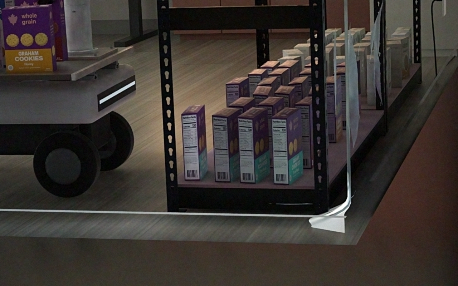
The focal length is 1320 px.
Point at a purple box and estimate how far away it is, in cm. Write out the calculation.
Location: (37, 30)
Endpoints: (26, 6), (31, 72)
Size in pixels = √((31 − 26)² + (72 − 6)²) = 66 px
Real size ≈ 18.9 cm
Distance = focal length × real size ÷ size in pixels = 1320 × 18.9 ÷ 66 = 378.0 cm
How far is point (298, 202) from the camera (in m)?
3.612
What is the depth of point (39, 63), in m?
3.759
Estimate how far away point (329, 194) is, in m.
3.614
